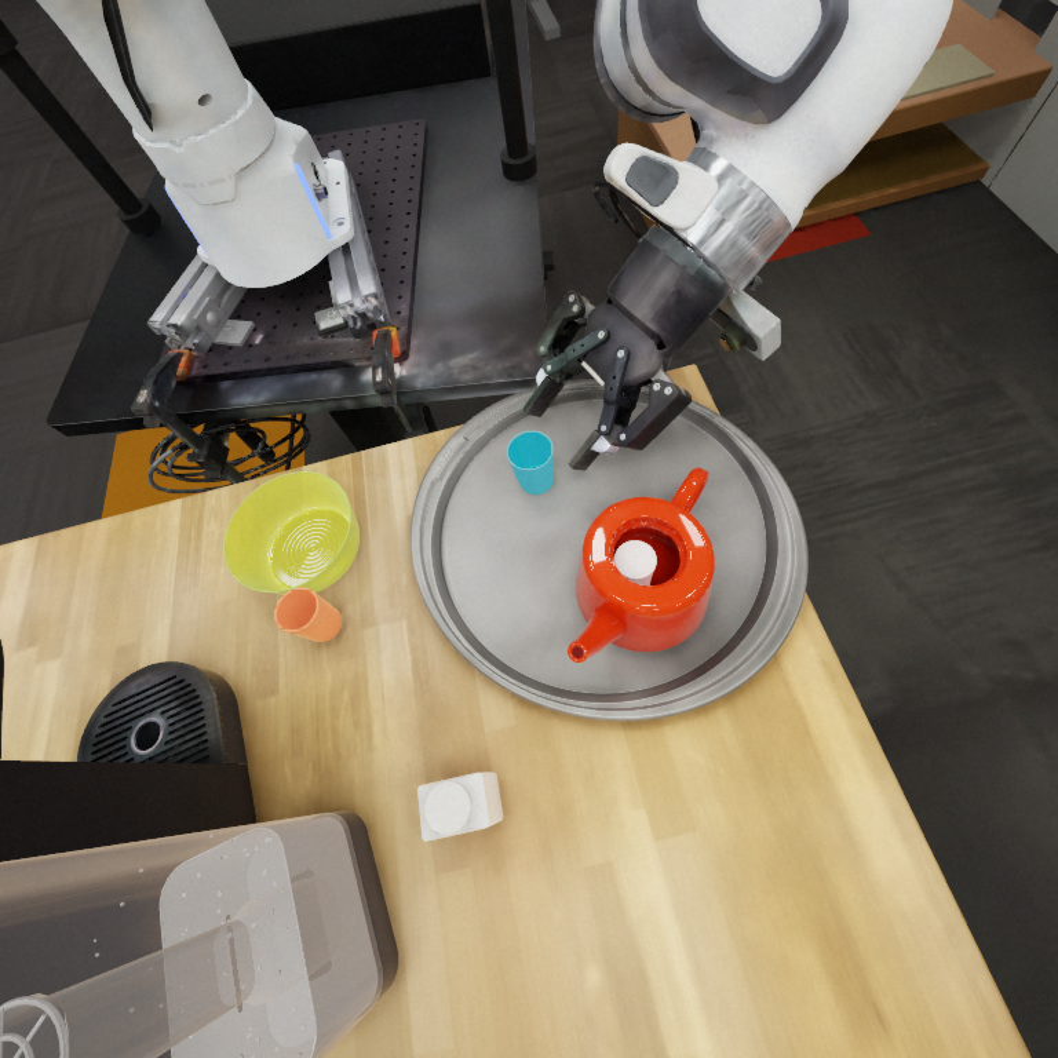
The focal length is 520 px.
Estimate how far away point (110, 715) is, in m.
0.445
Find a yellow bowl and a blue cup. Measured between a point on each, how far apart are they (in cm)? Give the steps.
Yellow bowl: pixel (320, 520), depth ~ 51.7 cm
Blue cup: pixel (529, 445), depth ~ 48.0 cm
Gap in the image plane ~ 22.1 cm
Depth gap = 51.7 - 48.0 = 3.7 cm
Straight-line distance = sqrt(gap in the image plane**2 + depth gap**2) = sqrt(22.1**2 + 3.7**2) = 22.4 cm
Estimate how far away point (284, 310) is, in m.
0.625
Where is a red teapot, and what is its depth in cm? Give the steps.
Position in the image: (655, 626)
Edge pixels: (580, 558), (713, 573)
Size in the image = sqrt((713 - 580)**2 + (573 - 558)**2) = 134 px
Actual size ~ 9.3 cm
Depth = focal length * actual size / size in the image = 520 * 9.3 / 134 = 36.1 cm
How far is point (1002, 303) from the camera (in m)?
1.409
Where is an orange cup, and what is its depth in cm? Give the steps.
Position in the image: (296, 602)
Edge pixels: (281, 598), (333, 637)
Size in the image = sqrt((333 - 281)**2 + (637 - 598)**2) = 65 px
Actual size ~ 5.7 cm
Depth = focal length * actual size / size in the image = 520 * 5.7 / 65 = 45.6 cm
